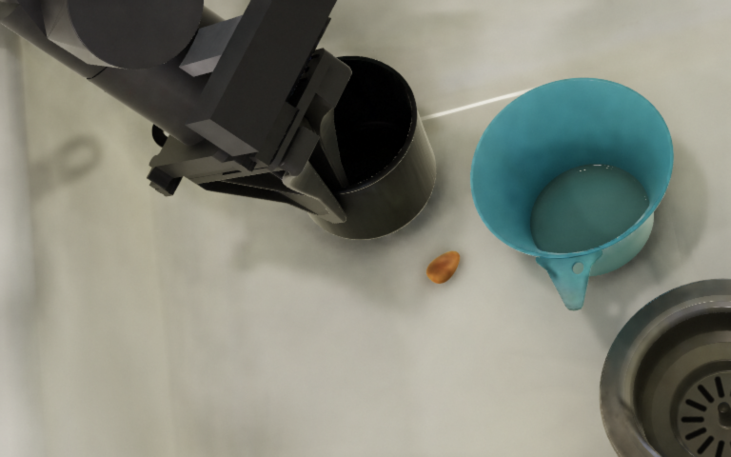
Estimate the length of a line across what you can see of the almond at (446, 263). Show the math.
True span: about 1.9 cm
Edges: (431, 279), (457, 253)
Span in the image = sqrt((457 - 431)^2 + (279 - 253)^2) = 37 px
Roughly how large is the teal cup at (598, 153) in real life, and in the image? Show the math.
True span: about 9.7 cm
Edges: (506, 244), (650, 102)
Span in the image = sqrt((650 - 506)^2 + (244 - 102)^2) = 202 px
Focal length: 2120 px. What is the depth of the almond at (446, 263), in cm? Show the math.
Distance from the camera = focal length * true span / span in the image = 2120 * 1.9 / 37 = 108.9 cm
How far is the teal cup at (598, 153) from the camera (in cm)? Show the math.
Distance from the camera = focal length * true span / span in the image = 2120 * 9.7 / 202 = 101.8 cm
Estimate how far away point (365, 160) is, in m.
1.089
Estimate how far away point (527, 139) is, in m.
1.040
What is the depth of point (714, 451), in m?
1.027
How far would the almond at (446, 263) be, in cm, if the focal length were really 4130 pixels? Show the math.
Distance from the camera = focal length * true span / span in the image = 4130 * 1.9 / 37 = 212.1 cm
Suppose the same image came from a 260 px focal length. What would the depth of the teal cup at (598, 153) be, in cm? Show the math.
Distance from the camera = focal length * true span / span in the image = 260 * 9.7 / 202 = 12.5 cm
